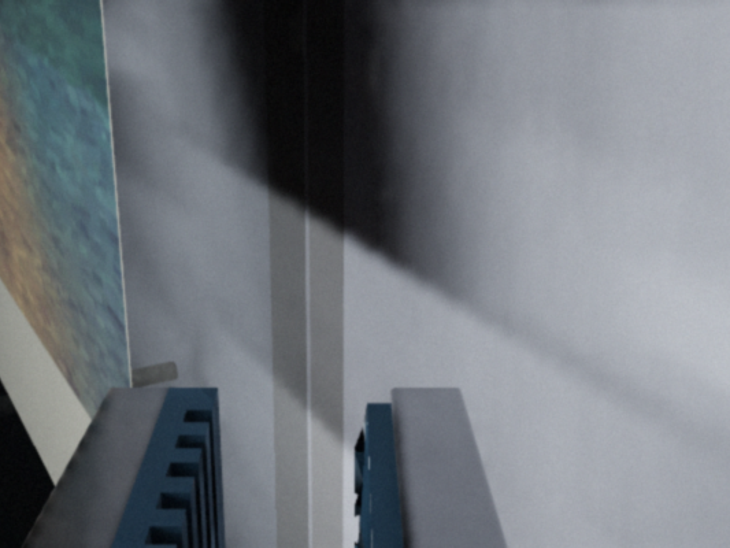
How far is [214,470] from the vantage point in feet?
0.274

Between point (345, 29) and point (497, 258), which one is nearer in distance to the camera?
point (497, 258)

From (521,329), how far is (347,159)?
5.1 cm

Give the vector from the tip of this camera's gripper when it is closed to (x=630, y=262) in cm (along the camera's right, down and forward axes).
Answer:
(3.7, -2.2, 3.0)

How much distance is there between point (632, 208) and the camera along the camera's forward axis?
0.383 feet

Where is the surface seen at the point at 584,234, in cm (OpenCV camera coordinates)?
(2.6, -0.5, 12.6)

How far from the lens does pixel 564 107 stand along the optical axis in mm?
122

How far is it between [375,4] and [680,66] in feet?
0.203

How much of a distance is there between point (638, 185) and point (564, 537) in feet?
0.202

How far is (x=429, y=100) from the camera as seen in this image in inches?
5.87

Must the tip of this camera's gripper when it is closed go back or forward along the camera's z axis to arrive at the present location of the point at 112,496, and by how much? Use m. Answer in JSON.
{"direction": "back", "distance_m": 0.019}

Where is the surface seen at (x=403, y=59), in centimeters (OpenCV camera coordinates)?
(0.6, -3.1, 15.2)

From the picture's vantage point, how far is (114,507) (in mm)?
69

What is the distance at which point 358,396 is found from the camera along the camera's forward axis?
0.211 metres

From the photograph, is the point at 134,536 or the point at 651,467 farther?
the point at 651,467

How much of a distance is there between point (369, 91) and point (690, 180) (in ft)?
0.227

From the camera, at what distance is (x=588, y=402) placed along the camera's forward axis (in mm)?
136

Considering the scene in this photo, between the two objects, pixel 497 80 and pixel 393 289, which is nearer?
pixel 497 80

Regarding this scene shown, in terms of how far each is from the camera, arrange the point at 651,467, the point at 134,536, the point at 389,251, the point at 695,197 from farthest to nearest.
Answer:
the point at 389,251, the point at 651,467, the point at 695,197, the point at 134,536

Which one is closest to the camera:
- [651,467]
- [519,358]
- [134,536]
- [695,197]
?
[134,536]

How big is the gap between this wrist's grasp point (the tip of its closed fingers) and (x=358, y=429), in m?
0.128

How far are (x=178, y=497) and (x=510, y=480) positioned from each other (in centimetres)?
10.0

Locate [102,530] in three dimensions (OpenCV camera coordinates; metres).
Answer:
(-0.017, 0.016, 0.066)

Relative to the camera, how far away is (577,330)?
0.438ft

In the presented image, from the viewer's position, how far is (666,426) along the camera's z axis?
0.404ft
